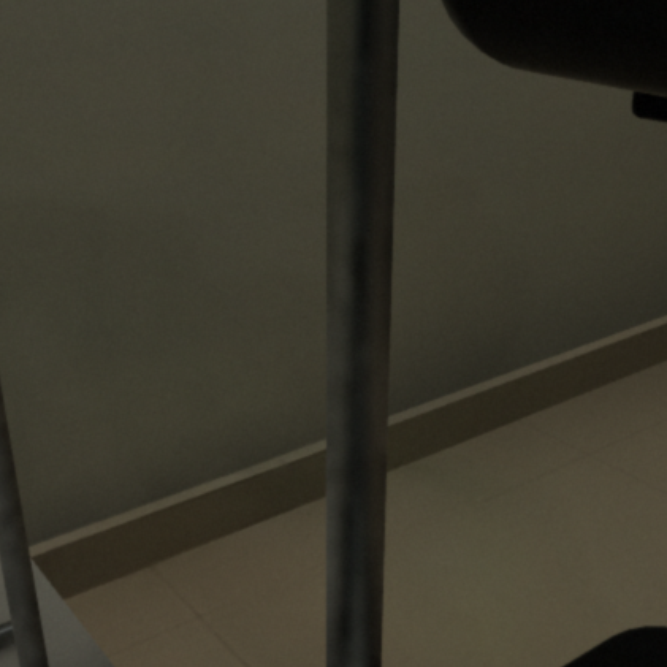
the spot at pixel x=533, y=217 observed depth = 191cm.
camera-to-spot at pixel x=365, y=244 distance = 13cm.
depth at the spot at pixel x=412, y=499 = 176cm.
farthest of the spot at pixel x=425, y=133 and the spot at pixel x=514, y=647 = The spot at pixel x=425, y=133.
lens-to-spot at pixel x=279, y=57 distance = 149cm.
